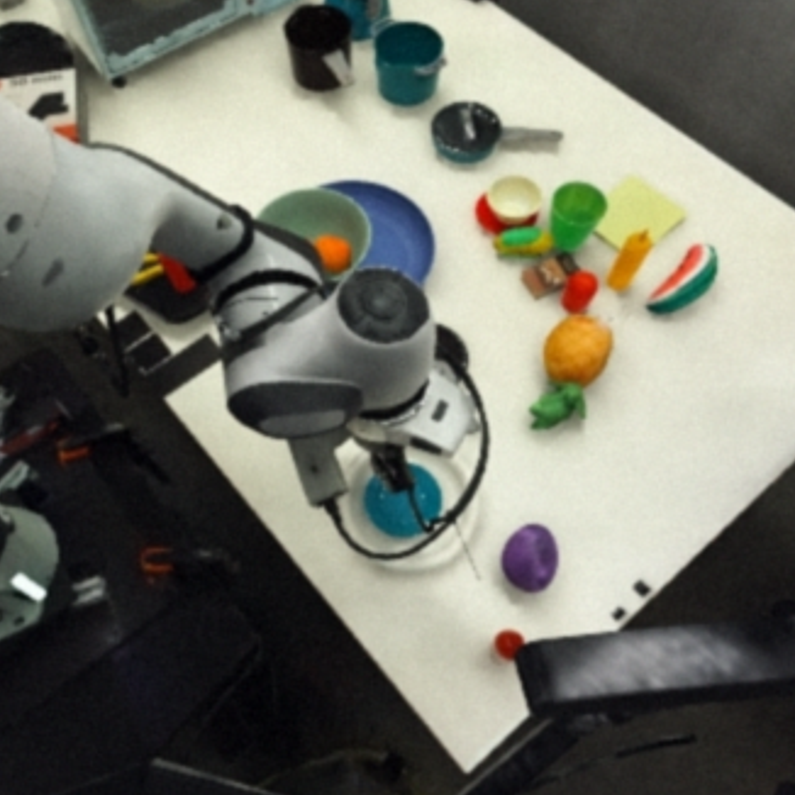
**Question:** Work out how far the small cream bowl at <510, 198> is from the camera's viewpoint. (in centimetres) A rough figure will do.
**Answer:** 106 cm.

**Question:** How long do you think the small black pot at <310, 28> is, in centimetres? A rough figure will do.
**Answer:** 14 cm.

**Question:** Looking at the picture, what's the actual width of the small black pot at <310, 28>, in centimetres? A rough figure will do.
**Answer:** 10 cm.

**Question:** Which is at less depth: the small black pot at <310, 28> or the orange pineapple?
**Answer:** The orange pineapple.

